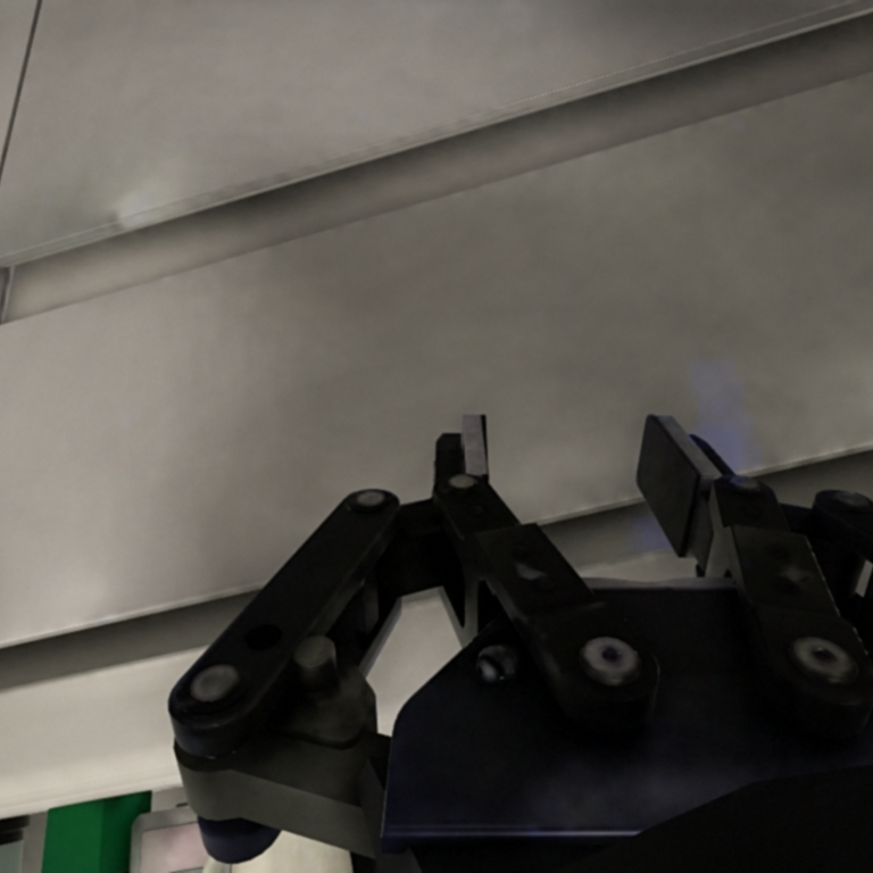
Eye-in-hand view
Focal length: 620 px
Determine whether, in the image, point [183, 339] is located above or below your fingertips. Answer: above
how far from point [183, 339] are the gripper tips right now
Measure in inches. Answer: roughly 7.9 inches
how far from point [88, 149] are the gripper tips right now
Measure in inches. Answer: roughly 13.8 inches
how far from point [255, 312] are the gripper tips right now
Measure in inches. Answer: roughly 7.0 inches
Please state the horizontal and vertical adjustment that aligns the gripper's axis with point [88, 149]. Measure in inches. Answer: left 9.5 inches, then up 3.0 inches
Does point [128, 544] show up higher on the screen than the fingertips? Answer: no
